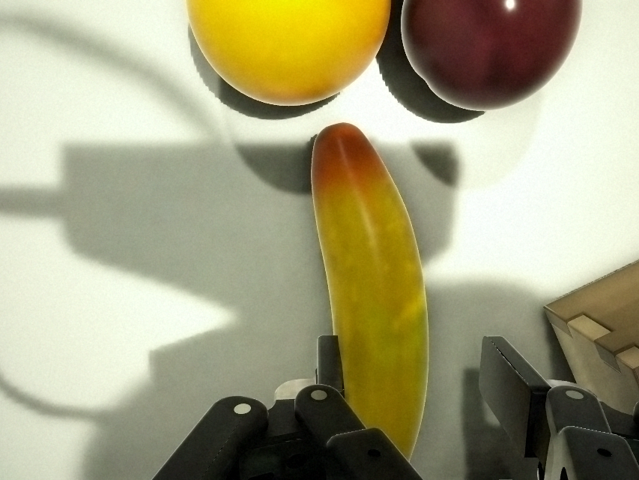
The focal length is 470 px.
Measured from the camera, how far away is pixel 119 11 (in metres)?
0.166

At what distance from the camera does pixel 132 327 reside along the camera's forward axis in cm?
19.0

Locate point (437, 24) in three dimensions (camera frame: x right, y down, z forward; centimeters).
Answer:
(3.3, -6.0, 13.1)

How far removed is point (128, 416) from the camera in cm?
19.8

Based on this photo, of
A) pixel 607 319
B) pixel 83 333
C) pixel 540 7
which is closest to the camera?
pixel 540 7

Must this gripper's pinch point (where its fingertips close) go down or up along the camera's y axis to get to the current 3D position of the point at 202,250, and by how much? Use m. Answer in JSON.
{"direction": "up", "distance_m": 0.037}

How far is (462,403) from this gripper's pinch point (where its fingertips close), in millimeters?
53

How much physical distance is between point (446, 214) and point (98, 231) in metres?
0.136

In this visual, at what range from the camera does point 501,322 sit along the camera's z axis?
0.637 ft

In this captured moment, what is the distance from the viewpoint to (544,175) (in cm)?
18.3

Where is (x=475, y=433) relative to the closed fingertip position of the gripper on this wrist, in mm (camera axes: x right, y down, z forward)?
(36, 42, 37)

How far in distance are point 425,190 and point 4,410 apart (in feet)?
0.643

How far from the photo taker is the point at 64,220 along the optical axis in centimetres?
18.0

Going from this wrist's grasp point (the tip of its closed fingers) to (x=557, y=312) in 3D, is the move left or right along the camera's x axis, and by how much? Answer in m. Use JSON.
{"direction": "right", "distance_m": 0.061}

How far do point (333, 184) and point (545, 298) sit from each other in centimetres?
10.6

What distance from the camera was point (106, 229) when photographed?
181 millimetres

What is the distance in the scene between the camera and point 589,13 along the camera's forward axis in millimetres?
171

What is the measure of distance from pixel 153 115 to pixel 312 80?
7.2cm

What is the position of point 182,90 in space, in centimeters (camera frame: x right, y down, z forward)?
(-5.0, -5.5, 17.2)

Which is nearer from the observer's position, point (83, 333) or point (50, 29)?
point (50, 29)

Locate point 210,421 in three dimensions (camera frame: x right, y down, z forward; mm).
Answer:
(-25, 41, 106)

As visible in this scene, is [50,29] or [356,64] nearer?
[356,64]

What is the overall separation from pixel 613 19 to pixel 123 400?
241 mm

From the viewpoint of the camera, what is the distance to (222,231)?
0.601ft

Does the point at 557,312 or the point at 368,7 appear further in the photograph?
the point at 557,312

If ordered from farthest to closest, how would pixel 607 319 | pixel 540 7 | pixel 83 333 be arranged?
pixel 83 333, pixel 607 319, pixel 540 7

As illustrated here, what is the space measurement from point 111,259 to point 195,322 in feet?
0.135
